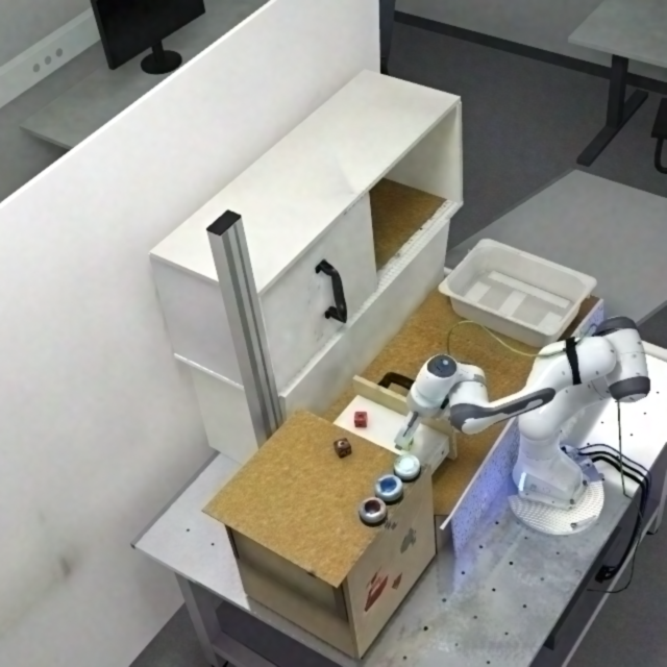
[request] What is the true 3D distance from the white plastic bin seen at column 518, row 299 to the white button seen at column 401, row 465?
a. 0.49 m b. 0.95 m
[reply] b
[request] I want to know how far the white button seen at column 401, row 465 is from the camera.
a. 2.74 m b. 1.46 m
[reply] a
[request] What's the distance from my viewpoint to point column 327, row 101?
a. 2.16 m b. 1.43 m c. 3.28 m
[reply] c
